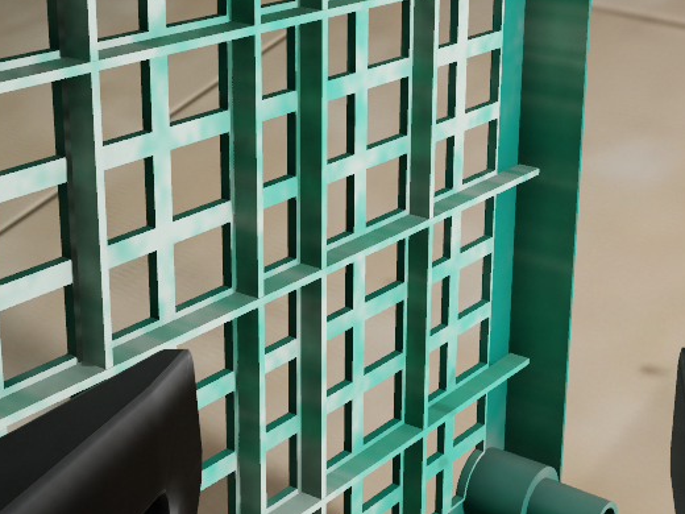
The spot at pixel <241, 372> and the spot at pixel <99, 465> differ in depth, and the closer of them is the spot at pixel <99, 465>.
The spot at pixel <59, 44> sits 248 millimeters from the camera.
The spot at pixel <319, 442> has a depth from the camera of 333 millimeters.
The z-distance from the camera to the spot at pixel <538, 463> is 413 millimeters.
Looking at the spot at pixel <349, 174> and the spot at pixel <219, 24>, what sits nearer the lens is the spot at pixel <219, 24>.
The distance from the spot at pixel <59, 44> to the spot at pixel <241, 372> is 93 millimeters.
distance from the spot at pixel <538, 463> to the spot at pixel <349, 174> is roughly 130 millimeters
